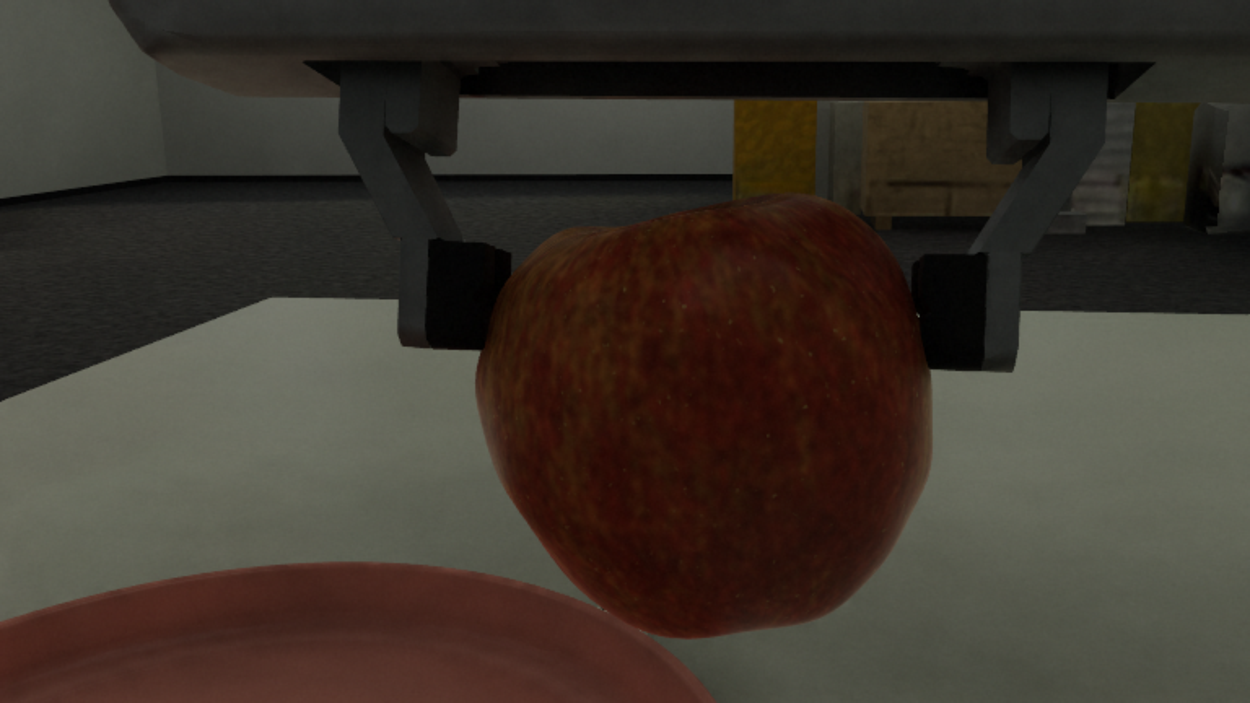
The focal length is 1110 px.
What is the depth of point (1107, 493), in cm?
39.8
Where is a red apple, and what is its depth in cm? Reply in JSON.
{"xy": [785, 436], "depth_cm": 15.2}
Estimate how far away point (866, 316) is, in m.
0.158
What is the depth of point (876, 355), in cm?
15.7
